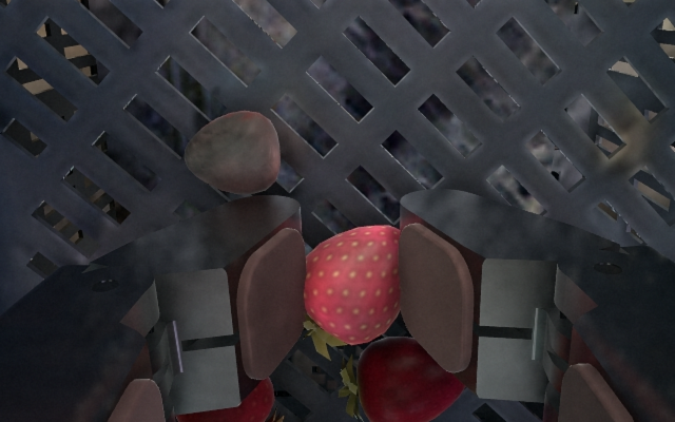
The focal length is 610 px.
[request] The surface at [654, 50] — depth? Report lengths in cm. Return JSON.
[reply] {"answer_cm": 16.5}
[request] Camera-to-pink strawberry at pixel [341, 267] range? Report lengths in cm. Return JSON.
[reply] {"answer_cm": 15.0}
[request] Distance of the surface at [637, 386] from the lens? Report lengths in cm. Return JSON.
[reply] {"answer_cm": 7.9}
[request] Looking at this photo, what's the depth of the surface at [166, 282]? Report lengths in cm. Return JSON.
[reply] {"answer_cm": 12.0}
